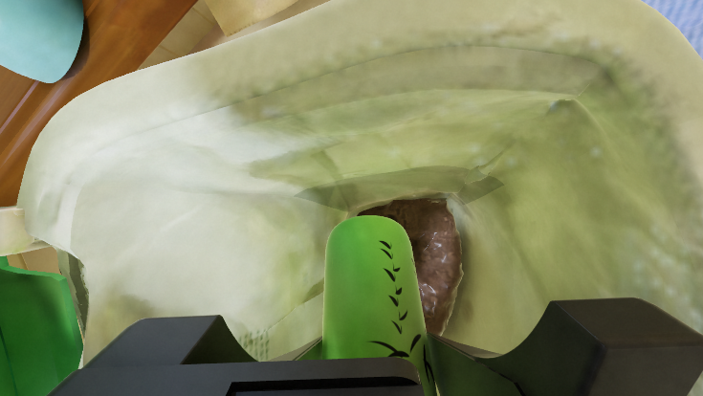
Does the gap between the lens and the spot at <548, 25> exceed 80 millimetres?
No.
Camera distance of the spot at <222, 152>? I need it in millimetres.
76 millimetres.
Estimate how far from the lens the spot at <438, 321> is. I need it in millimetres.
220 millimetres.
The spot at <438, 321> and the spot at <219, 231>: distance? I need it in millimetres.
210 millimetres.
Measured from the camera, is the spot at <488, 142> farther than the spot at <416, 107>?
Yes.
Of the spot at <219, 231> and the spot at <140, 36>, which sits deeper in the scene?
The spot at <140, 36>.
